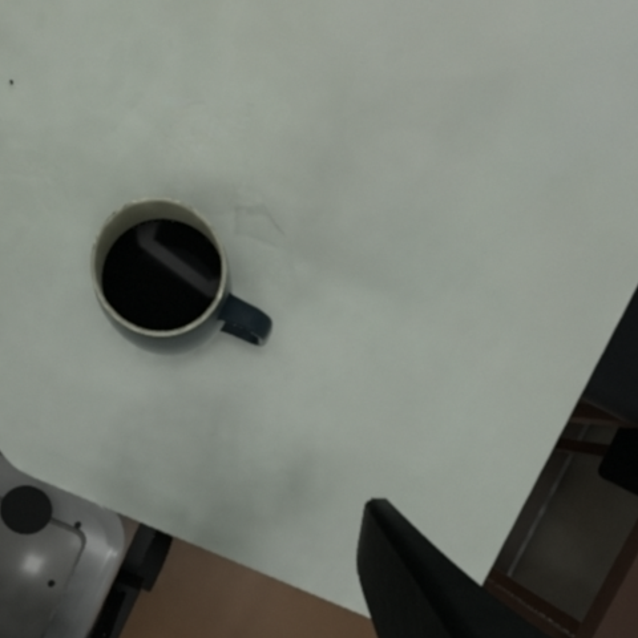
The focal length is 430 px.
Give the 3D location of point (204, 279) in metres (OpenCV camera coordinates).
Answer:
(-0.083, -0.019, 0.291)

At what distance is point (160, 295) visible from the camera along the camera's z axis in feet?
0.920

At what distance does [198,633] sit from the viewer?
0.911 m

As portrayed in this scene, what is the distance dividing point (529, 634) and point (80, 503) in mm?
596

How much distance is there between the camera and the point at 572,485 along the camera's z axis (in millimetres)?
1133

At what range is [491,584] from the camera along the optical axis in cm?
77.2

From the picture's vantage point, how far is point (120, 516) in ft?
1.666

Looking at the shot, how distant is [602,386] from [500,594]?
389 millimetres

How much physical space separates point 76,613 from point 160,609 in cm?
56.1

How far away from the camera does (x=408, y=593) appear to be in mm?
77

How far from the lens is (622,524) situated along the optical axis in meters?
0.974

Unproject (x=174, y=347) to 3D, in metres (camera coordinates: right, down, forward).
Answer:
(-0.097, 0.022, 0.263)

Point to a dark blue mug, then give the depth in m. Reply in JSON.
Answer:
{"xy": [153, 277], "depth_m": 0.281}

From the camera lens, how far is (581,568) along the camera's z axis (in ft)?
3.190
